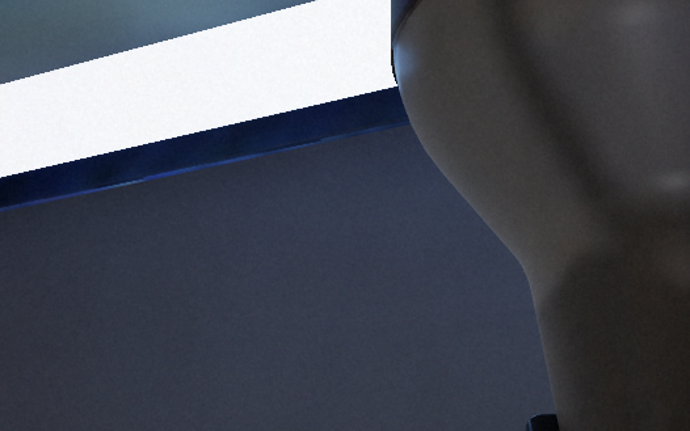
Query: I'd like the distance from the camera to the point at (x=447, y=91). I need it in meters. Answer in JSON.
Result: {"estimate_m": 0.153}
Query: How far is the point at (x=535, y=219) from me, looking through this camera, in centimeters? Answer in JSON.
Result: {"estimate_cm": 15.1}
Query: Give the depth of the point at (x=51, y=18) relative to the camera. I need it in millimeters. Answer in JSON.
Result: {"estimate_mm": 549}
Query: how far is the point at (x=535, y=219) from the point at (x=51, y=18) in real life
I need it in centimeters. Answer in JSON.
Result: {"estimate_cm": 43.1}
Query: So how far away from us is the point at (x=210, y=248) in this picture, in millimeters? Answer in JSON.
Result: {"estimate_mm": 531}
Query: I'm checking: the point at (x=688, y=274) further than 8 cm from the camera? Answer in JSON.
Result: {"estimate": true}
